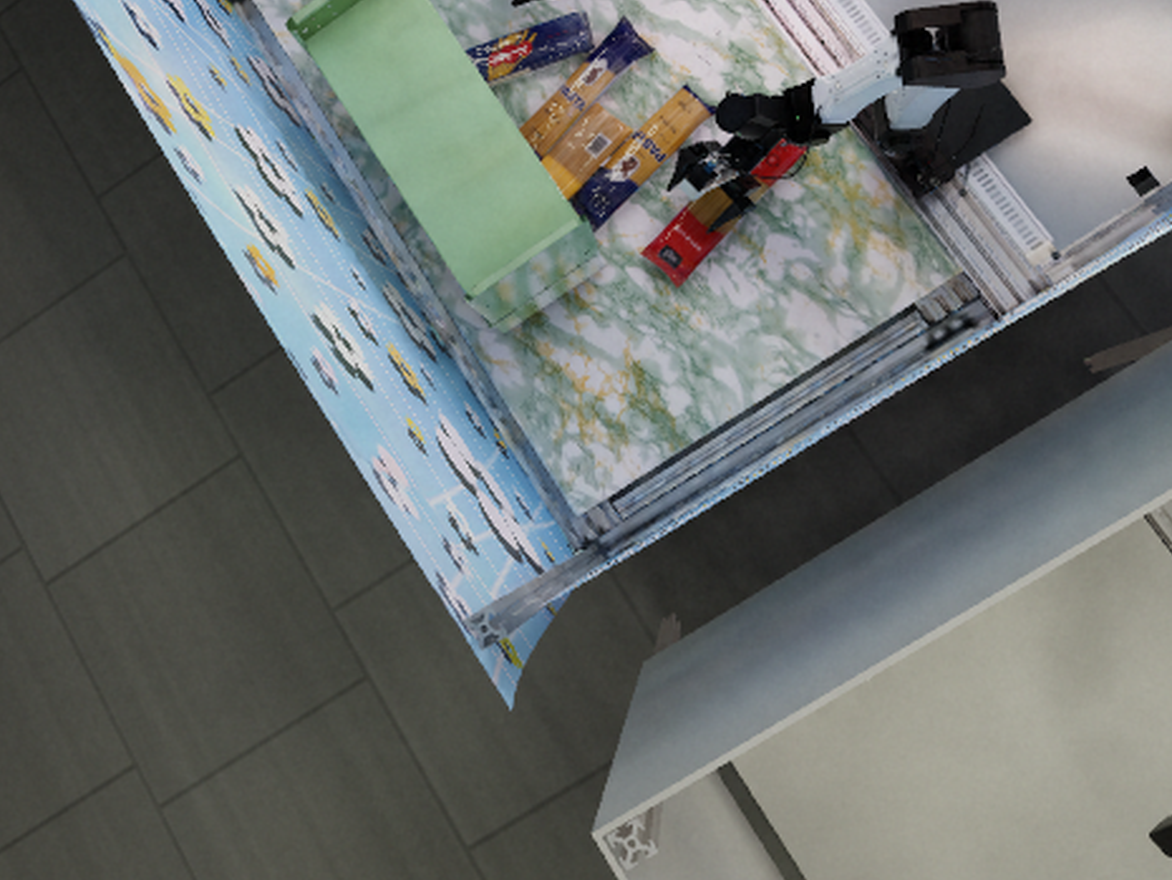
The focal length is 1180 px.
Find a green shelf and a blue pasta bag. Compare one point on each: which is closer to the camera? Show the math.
Green shelf: pixel (391, 23), depth ≈ 177.2 cm
Blue pasta bag: pixel (497, 61), depth ≈ 197.5 cm
Depths: 177.2 < 197.5
Closer: green shelf
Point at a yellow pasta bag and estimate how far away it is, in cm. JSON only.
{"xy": [586, 147], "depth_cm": 193.0}
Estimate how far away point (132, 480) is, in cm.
288.8
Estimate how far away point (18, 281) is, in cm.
302.6
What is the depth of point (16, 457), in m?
2.965
